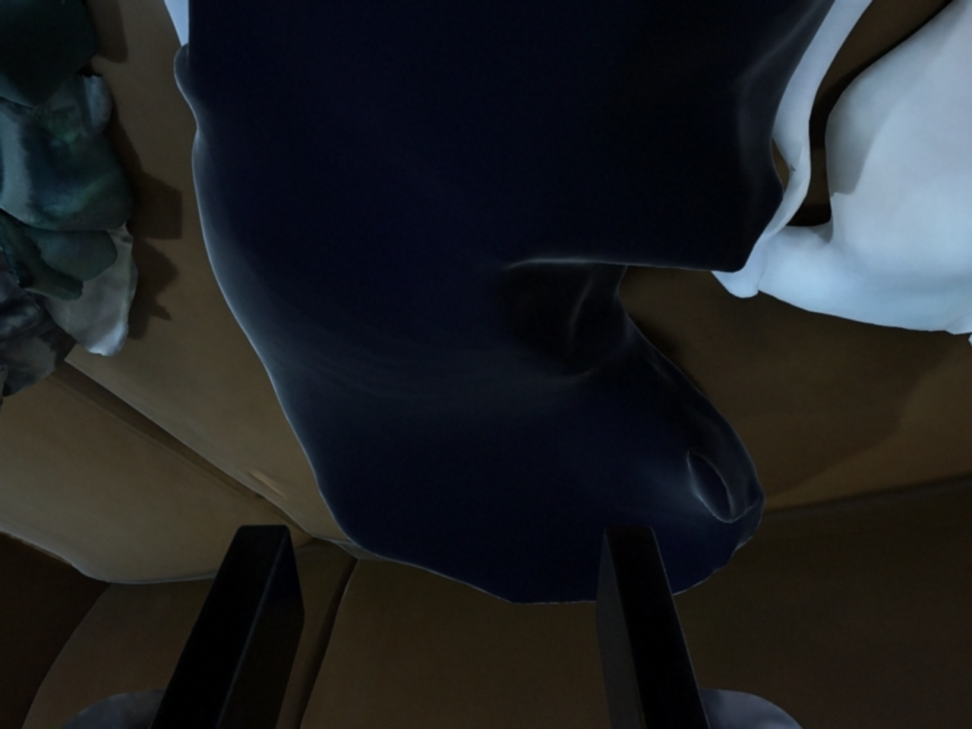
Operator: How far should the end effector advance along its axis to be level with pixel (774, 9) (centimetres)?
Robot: around 5.2 cm
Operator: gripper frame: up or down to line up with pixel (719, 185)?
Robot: up
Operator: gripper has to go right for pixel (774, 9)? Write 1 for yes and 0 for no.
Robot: 1
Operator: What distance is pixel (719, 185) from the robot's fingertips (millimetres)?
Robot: around 102 mm
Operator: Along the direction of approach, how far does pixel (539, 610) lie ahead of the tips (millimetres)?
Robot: around 243 mm
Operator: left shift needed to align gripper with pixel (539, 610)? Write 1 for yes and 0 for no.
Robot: 0
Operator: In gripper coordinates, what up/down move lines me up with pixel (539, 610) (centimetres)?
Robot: down: 28.3 cm
